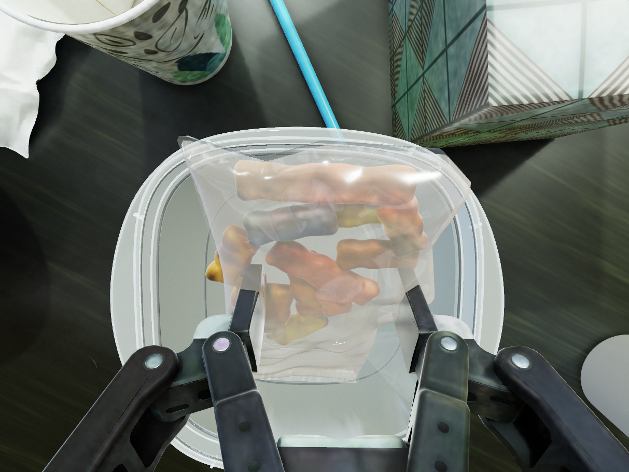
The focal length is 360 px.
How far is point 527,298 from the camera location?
25.2 cm

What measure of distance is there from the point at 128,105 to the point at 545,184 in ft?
0.90

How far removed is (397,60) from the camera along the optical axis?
0.21 metres

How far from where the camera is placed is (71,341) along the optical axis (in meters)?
0.25

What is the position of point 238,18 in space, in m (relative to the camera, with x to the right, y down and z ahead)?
(-0.047, -0.135, 0.227)

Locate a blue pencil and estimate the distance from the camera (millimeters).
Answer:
(301, 57), 223 millimeters

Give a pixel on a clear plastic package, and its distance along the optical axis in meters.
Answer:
(356, 230), 0.113 meters

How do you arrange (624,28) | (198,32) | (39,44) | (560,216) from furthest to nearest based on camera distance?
(560,216)
(39,44)
(198,32)
(624,28)

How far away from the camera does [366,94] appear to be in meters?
0.23

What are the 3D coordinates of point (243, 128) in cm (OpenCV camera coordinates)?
(-4.5, -6.9, 23.4)

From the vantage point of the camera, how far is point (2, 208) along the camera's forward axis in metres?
0.24

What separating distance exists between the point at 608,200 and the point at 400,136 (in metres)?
0.15

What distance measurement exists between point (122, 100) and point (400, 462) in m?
0.25

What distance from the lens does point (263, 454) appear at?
78 millimetres

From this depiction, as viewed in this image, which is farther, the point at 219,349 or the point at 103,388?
the point at 103,388

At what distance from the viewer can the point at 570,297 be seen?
0.827 ft

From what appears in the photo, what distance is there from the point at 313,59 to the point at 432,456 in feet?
0.73

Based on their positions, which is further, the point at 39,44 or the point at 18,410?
the point at 18,410

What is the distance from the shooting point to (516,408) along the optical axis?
0.10 m
